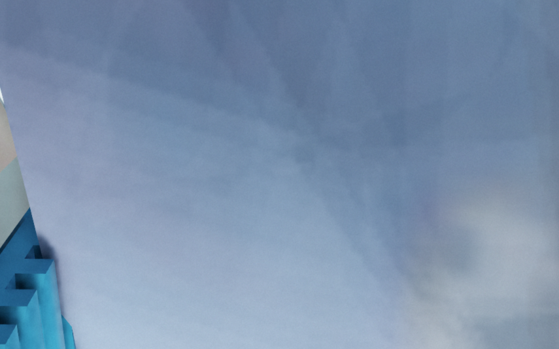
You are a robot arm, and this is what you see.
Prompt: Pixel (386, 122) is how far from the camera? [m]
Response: ~0.040 m

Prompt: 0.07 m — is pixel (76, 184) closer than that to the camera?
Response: yes

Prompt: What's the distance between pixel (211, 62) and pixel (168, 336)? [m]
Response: ~0.022 m

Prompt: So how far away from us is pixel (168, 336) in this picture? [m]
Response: ~0.054 m

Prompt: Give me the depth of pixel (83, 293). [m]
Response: ~0.055 m

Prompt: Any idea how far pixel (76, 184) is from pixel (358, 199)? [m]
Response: ~0.018 m

